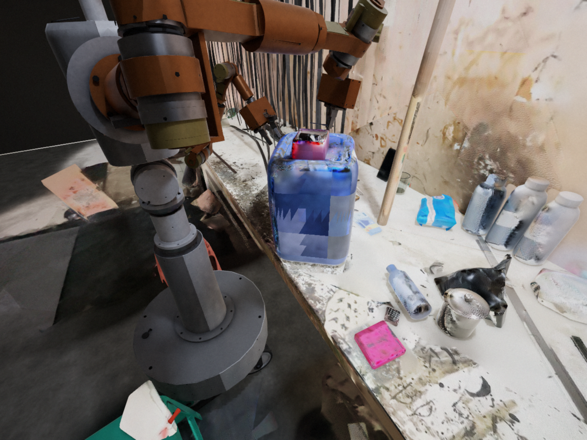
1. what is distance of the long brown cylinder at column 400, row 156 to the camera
870 millimetres
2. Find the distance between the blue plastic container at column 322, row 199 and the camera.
701 millimetres
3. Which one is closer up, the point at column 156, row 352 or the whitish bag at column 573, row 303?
the whitish bag at column 573, row 303
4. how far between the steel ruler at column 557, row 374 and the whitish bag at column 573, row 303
228 millimetres
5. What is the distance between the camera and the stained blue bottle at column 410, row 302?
689 millimetres
